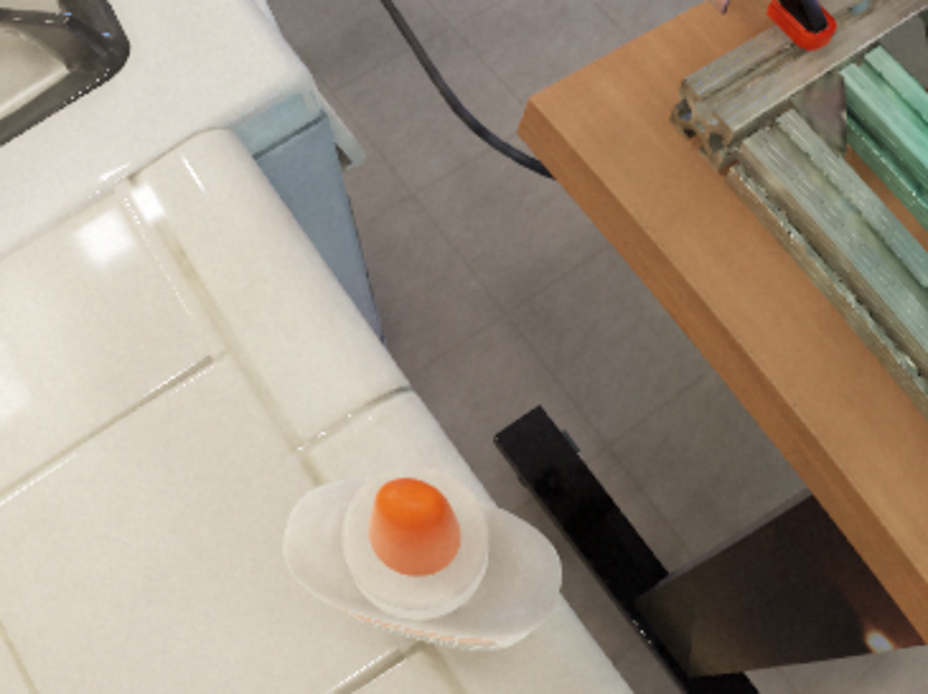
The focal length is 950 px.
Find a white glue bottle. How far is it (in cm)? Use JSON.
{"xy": [507, 570], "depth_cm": 17.5}
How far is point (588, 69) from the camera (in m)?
0.497
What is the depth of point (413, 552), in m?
0.146
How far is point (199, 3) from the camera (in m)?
0.362
